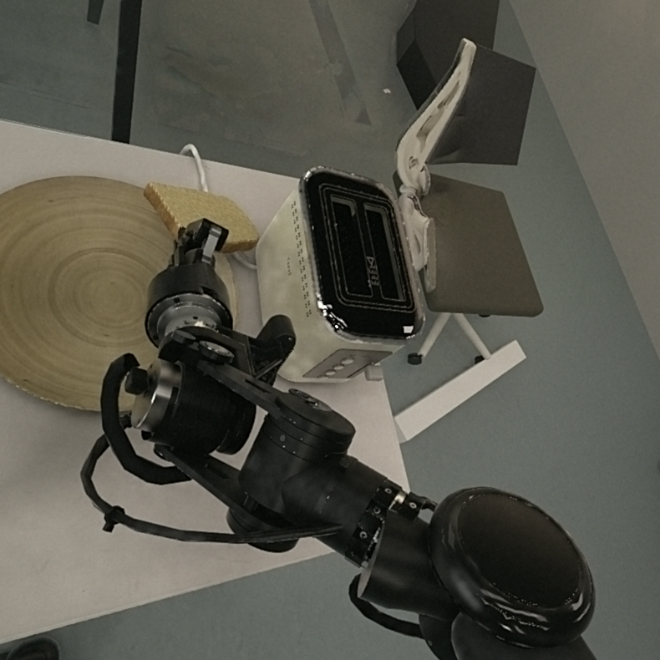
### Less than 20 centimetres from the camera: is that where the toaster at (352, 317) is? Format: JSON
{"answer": false}

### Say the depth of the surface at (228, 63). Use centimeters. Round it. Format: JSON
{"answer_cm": 197}

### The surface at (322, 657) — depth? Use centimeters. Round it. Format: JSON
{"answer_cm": 125}

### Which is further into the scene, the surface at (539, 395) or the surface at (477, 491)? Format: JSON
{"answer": "surface at (539, 395)"}

